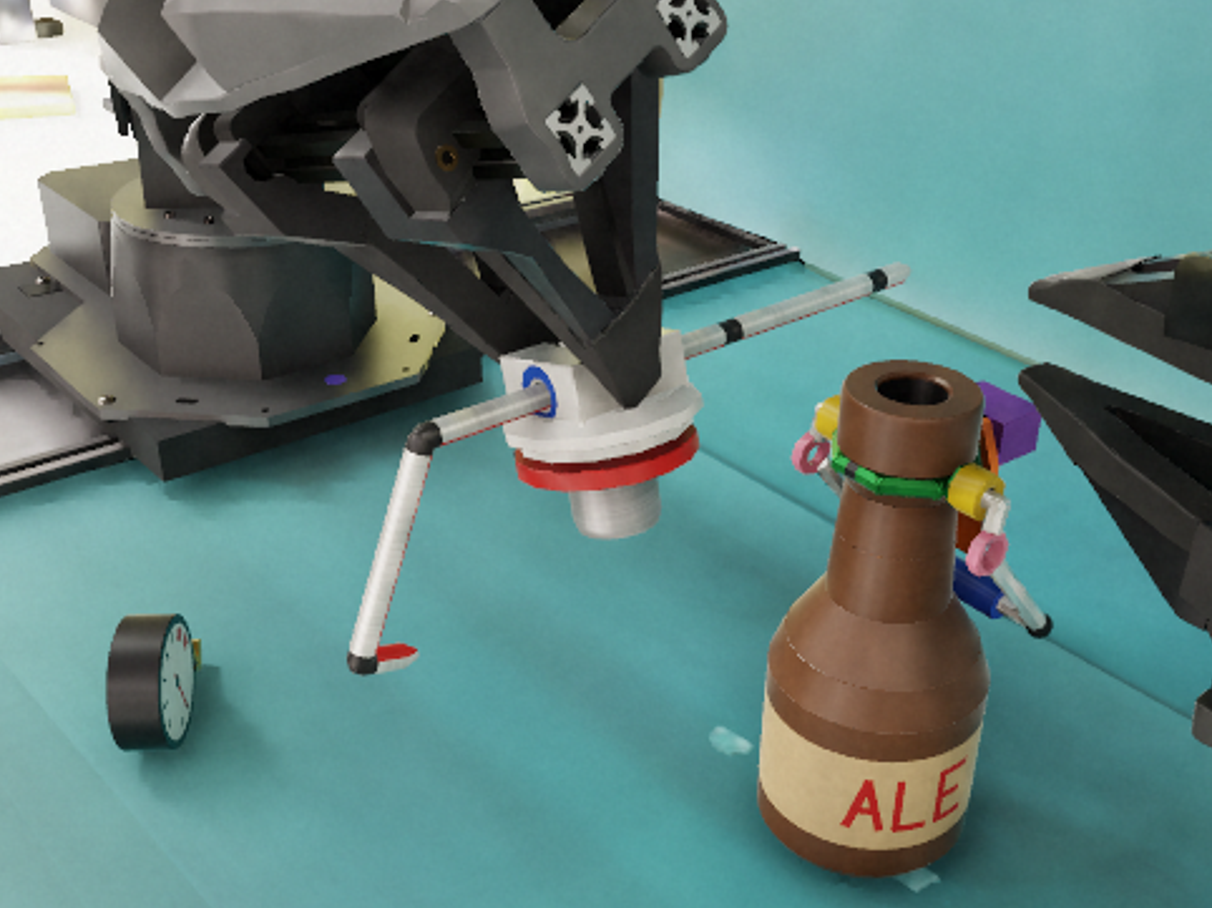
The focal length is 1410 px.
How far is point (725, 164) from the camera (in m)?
1.035
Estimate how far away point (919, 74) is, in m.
0.890
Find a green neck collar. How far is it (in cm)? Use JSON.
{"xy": [966, 479], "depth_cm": 42.1}
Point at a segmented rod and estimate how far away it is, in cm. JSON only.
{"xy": [403, 496], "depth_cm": 30.0}
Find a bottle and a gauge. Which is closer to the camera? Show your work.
Bottle: at (901, 720), depth ≈ 45.1 cm
Gauge: at (152, 662), depth ≈ 50.1 cm
Depths: 45.1 < 50.1
Closer: bottle
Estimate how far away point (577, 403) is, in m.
0.308
